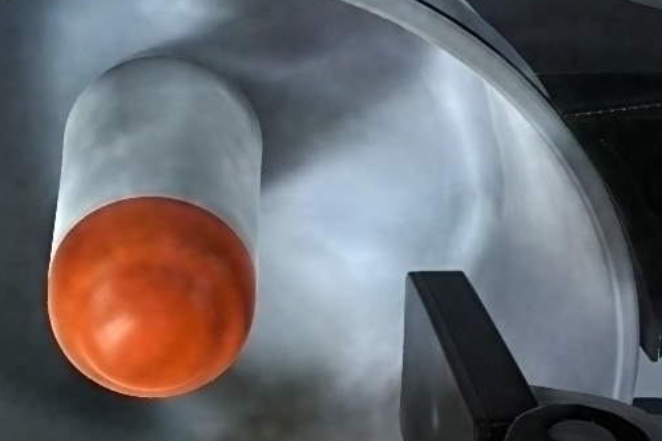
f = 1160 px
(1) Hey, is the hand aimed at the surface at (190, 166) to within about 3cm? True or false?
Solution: True
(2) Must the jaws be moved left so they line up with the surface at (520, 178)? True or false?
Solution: False
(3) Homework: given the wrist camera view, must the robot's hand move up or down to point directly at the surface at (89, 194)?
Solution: Up
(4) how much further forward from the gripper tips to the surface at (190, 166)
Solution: About 2.2cm
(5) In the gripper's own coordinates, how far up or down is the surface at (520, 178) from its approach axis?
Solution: Up 0.6cm
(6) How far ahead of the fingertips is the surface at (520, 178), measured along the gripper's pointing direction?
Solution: About 4.3cm
